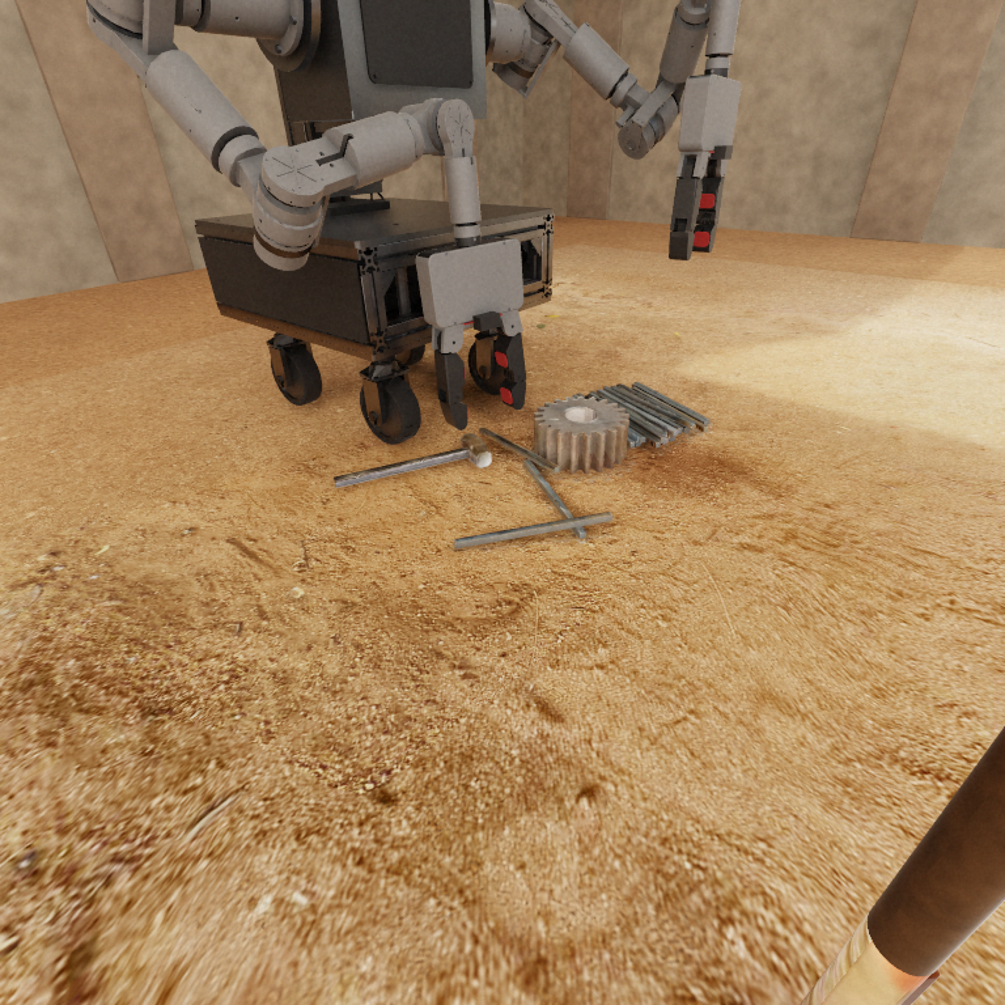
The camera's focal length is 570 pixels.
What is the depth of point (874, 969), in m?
0.246
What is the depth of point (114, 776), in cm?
55.9
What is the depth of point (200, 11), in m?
0.739
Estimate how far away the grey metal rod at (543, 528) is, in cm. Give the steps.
Real size ~ 25.0 cm
Edge pixels: (454, 544), (612, 516)
Apparent size = sqrt((612 - 454)**2 + (544 - 516)**2) = 160 px
Distance = focal length * real size / apparent size = 570 * 25.0 / 160 = 89.1 cm
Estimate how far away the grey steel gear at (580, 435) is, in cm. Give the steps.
Real size ~ 17.6 cm
Edge pixels: (533, 435), (627, 435)
Apparent size = 627 - 533 = 94 px
Distance = focal length * real size / apparent size = 570 * 17.6 / 94 = 106.7 cm
